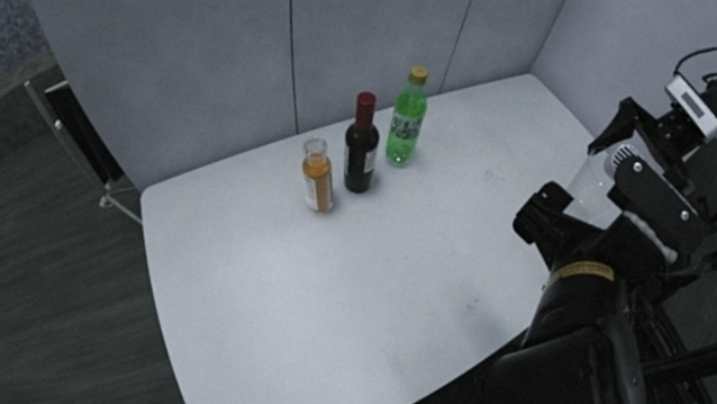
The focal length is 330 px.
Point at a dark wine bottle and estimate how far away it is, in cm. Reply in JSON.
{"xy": [354, 168], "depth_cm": 59.7}
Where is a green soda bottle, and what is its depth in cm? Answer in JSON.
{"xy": [409, 116], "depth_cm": 59.3}
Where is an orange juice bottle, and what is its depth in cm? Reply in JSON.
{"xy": [312, 182], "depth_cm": 53.8}
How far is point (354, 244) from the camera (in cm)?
60.4
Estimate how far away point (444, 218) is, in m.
0.666
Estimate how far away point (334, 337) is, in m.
0.498
